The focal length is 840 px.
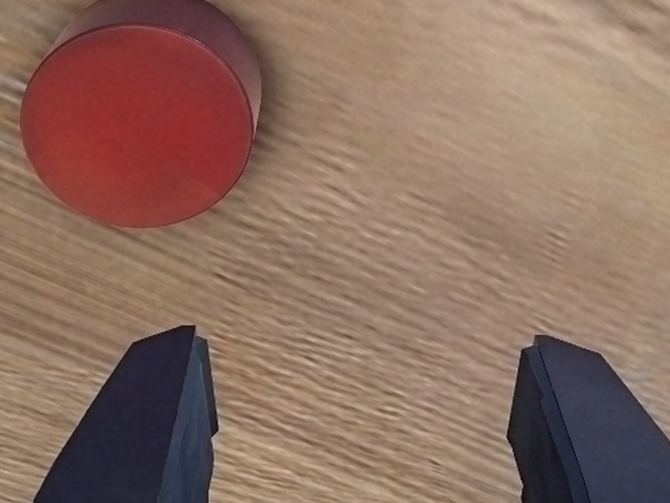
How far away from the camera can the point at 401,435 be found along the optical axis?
8.31 inches

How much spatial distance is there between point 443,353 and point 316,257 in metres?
0.040

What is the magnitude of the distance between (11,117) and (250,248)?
5.3 cm

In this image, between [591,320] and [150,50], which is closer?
[150,50]

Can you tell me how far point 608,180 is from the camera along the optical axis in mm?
165

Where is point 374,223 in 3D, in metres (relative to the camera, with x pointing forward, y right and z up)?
(0.172, 0.008, 0.006)

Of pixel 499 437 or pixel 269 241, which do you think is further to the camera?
pixel 499 437

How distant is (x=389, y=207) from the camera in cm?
17.0

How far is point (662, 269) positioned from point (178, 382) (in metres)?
0.109

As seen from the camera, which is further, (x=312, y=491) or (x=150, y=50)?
(x=312, y=491)

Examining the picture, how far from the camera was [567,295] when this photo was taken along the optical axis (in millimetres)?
183

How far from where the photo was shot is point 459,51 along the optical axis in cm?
14.9

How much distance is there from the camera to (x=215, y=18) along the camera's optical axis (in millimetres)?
141

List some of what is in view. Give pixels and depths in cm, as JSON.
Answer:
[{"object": "red disc", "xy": [127, 116], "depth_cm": 14.0}]

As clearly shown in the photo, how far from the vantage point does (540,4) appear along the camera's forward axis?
0.471 feet

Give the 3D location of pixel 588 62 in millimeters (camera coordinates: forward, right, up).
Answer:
(150, 45, 34)

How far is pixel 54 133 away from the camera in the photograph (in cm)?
14.2
